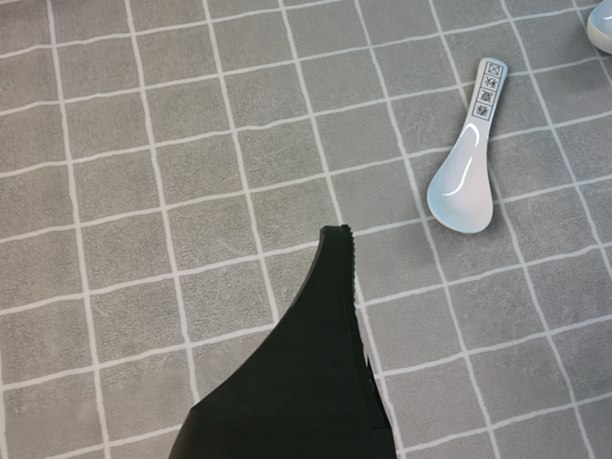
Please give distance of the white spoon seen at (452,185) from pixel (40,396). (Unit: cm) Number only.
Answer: 24.6
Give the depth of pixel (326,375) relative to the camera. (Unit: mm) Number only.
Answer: 64
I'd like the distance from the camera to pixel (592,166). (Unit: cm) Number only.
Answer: 30.3
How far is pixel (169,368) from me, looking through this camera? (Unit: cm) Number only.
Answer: 26.0
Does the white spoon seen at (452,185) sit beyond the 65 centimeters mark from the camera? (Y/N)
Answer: N
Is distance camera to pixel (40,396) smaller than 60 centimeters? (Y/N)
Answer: Y
